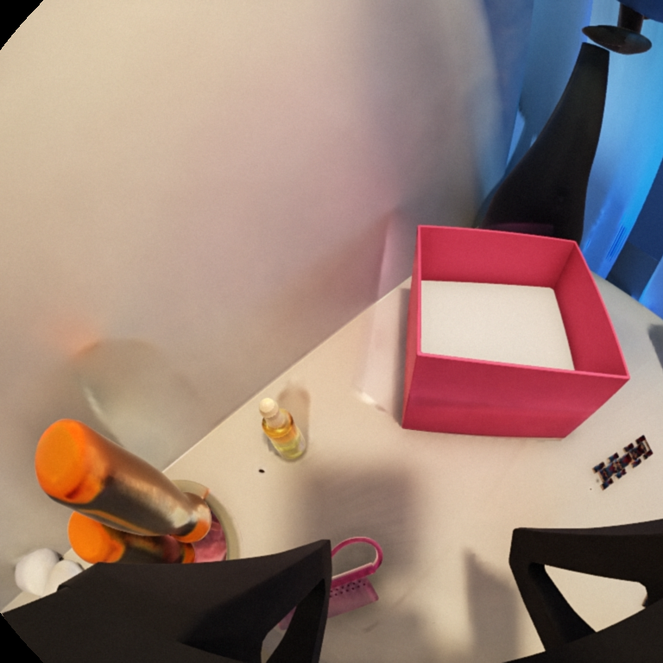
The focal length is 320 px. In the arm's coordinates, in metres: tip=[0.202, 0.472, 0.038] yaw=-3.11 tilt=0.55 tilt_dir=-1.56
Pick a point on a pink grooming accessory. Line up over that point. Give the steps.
Pink grooming accessory: pixel (351, 591)
Spot straight below the gripper: (405, 556)
Offset right in the image ≈ -0.026 m
Offset up in the image ≈ -0.017 m
Image right, in the arm's axes = (cos(yaw), sin(yaw)) = (cos(-3.11), sin(-3.11)) = (-1.000, -0.032)
Image up, in the arm's axes = (-sin(yaw), cos(yaw)) = (0.032, -1.000)
Move = offset right · image right + offset up · image up = -0.026 · (-1.000, -0.032) + (-0.017) · (0.032, -1.000) = (0.025, 0.018) m
New position = tip + move = (0.202, 0.472) + (0.025, 0.018) = (0.227, 0.490) m
Distance to move = √(0.025² + 0.018²) = 0.031 m
Lined up before moving (within 0.02 m)? 0.031 ≥ 0.02, so no
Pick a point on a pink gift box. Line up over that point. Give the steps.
Pink gift box: pixel (495, 371)
Spot straight below the gripper: (405, 556)
Offset right in the image ≈ 0.032 m
Offset up in the image ≈ 0.065 m
Image right, in the arm's axes = (cos(yaw), sin(yaw)) = (cos(-3.11), sin(-3.11)) = (-1.000, -0.032)
Image up, in the arm's axes = (-sin(yaw), cos(yaw)) = (0.032, -1.000)
Move = offset right · image right + offset up · image up = 0.032 · (-1.000, -0.032) + 0.065 · (0.032, -1.000) = (-0.030, -0.066) m
New position = tip + move = (0.202, 0.472) + (-0.030, -0.066) = (0.172, 0.406) m
Distance to move = √((-0.030)² + (-0.066)²) = 0.072 m
Lined up before moving (within 0.02 m)? 0.072 ≥ 0.02, so no
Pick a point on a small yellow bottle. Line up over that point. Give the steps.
Small yellow bottle: pixel (287, 448)
Spot straight below the gripper: (405, 556)
Offset right in the image ≈ -0.058 m
Offset up in the image ≈ 0.052 m
Image right, in the arm's axes = (cos(yaw), sin(yaw)) = (cos(-3.11), sin(-3.11)) = (-1.000, -0.032)
Image up, in the arm's axes = (-sin(yaw), cos(yaw)) = (0.032, -1.000)
Move = offset right · image right + offset up · image up = -0.058 · (-1.000, -0.032) + 0.052 · (0.032, -1.000) = (0.060, -0.050) m
New position = tip + move = (0.202, 0.472) + (0.060, -0.050) = (0.262, 0.422) m
Distance to move = √(0.060² + (-0.050)²) = 0.078 m
Lined up before moving (within 0.02 m)? 0.078 ≥ 0.02, so no
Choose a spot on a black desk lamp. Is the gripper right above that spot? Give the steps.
Black desk lamp: pixel (565, 147)
Spot straight below the gripper: (405, 556)
Offset right in the image ≈ 0.109 m
Offset up in the image ≈ 0.196 m
Image right, in the arm's axes = (cos(yaw), sin(yaw)) = (cos(-3.11), sin(-3.11)) = (-1.000, -0.032)
Image up, in the arm's axes = (-sin(yaw), cos(yaw)) = (0.032, -1.000)
Move = offset right · image right + offset up · image up = 0.109 · (-1.000, -0.032) + 0.196 · (0.032, -1.000) = (-0.103, -0.199) m
New position = tip + move = (0.202, 0.472) + (-0.103, -0.199) = (0.099, 0.273) m
Distance to move = √((-0.103)² + (-0.199)²) = 0.224 m
Lined up (within 0.02 m)? 0.224 ≥ 0.02, so no
